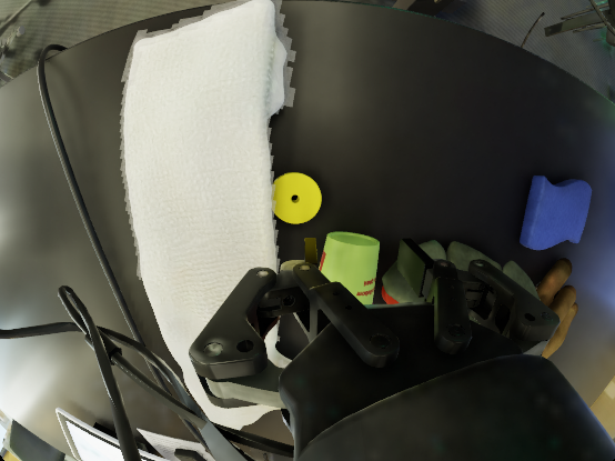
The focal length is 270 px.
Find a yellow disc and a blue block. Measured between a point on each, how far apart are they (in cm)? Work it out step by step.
Yellow disc: pixel (306, 191), depth: about 18.0 cm
Blue block: pixel (546, 206), depth: about 18.1 cm
Difference in the image plane: about 22.4 cm
Depth difference = 18.1 - 18.0 = 0.1 cm
Distance = sqrt(difference in the image plane^2 + depth difference^2) = sqrt(22.4^2 + 0.1^2) = 22.4 cm
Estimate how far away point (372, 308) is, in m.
0.096
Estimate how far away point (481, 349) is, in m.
0.068
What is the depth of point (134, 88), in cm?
14.1
